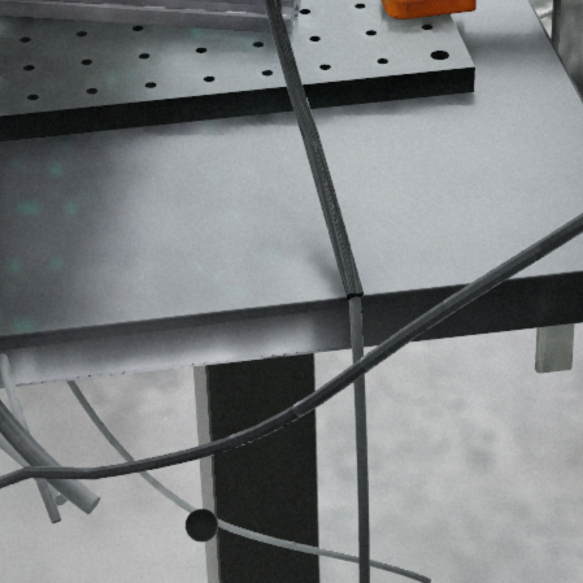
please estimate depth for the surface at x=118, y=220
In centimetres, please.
85.6 centimeters.
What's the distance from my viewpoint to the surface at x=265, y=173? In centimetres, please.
It's about 88.2 centimeters away.
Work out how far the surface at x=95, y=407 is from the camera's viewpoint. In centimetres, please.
The depth is 208.4 centimeters.
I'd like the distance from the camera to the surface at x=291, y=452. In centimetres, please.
Around 119.4 centimeters.
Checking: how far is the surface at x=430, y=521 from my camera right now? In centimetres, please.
Somewhere near 194.4 centimeters.
